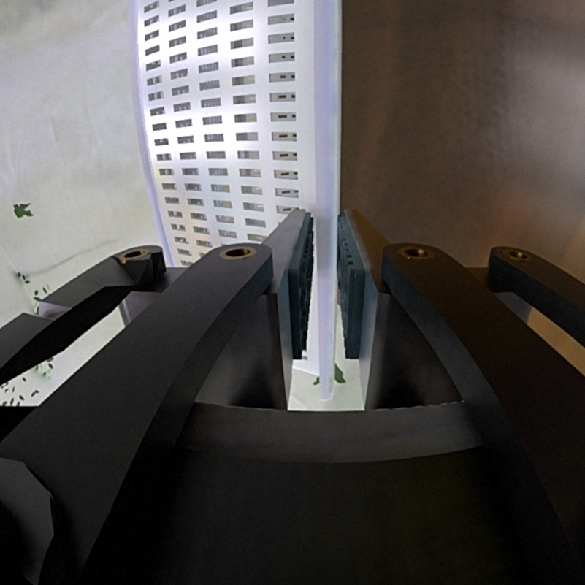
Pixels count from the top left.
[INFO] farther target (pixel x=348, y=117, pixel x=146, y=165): pixel x=348, y=117
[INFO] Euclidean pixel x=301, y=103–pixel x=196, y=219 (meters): 0.08
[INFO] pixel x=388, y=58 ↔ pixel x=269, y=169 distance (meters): 0.22
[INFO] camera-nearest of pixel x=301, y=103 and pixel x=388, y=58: pixel x=301, y=103
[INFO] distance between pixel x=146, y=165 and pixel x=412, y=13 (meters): 0.25
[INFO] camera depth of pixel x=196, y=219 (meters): 0.14
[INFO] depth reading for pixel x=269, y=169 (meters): 0.11
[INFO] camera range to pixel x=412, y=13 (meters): 0.15
